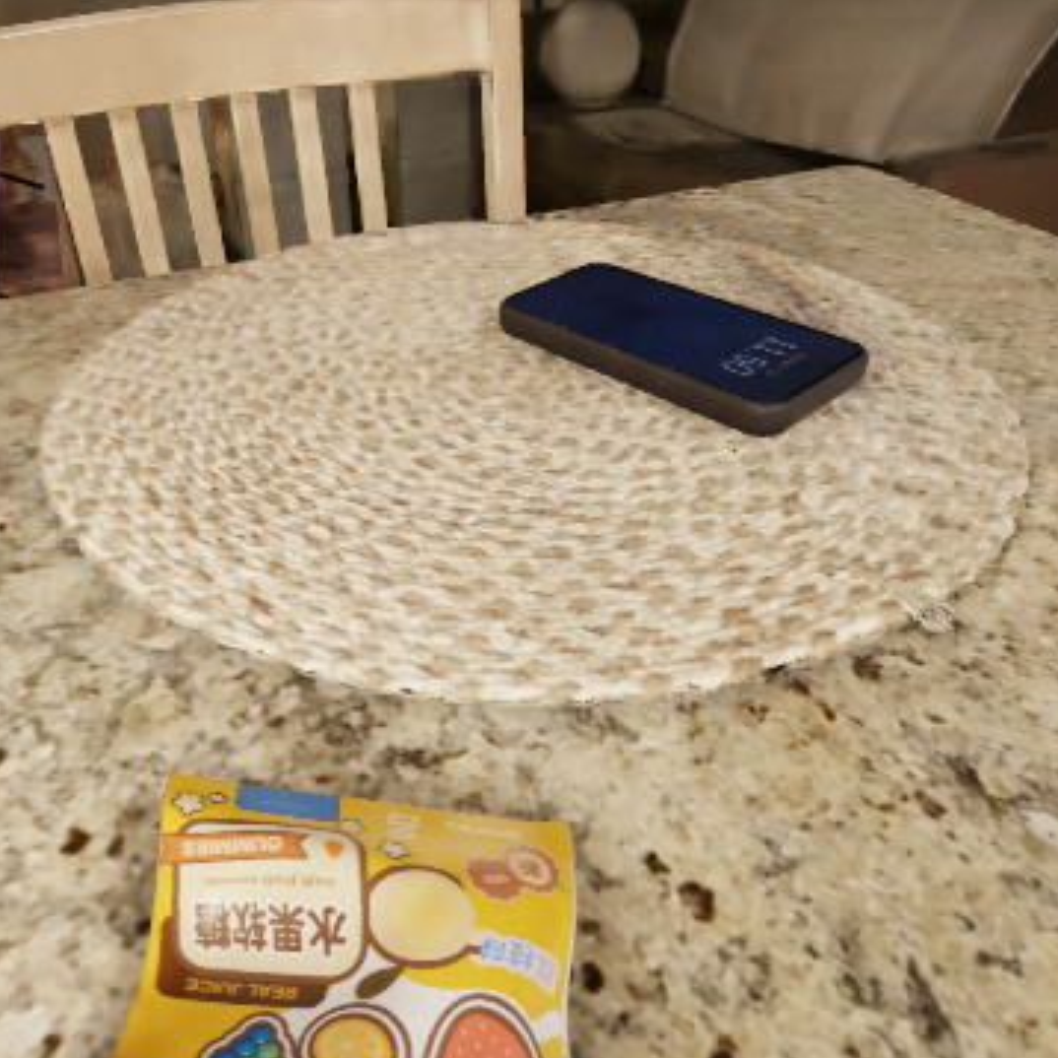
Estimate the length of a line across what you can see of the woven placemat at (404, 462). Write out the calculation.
Real size ≈ 35.3 cm
Edge pixels: (38, 462), (1028, 462)
Apparent size = 1028 - 38 = 990 px
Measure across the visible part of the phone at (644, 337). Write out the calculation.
Real size ≈ 14.6 cm
Edge pixels: (511, 295), (836, 398)
Apparent size = √((836 - 511)² + (398 - 295)²) = 341 px
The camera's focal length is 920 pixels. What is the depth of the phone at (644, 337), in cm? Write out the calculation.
Depth = focal length · real size / apparent size = 920 · 14.6 / 341 = 39.4 cm
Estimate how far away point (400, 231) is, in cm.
52.6
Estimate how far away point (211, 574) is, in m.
0.285
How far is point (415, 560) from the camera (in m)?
0.287
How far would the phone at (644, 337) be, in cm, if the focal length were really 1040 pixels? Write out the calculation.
Depth = focal length · real size / apparent size = 1040 · 14.6 / 341 = 44.5 cm
